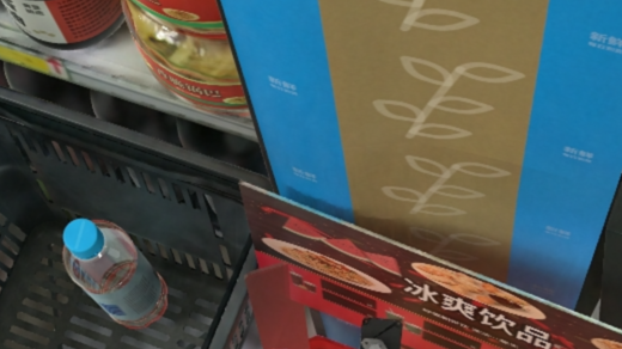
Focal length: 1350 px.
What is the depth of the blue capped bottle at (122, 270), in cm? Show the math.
True span ≈ 5.7 cm
Edges: (93, 298), (142, 253)
Span in the image = √((142 - 93)² + (298 - 253)²) = 67 px
Depth = focal length × true span / span in the image = 1350 × 5.7 / 67 = 114.9 cm
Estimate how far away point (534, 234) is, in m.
0.868
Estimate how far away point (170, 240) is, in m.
1.229
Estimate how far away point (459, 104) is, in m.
0.703
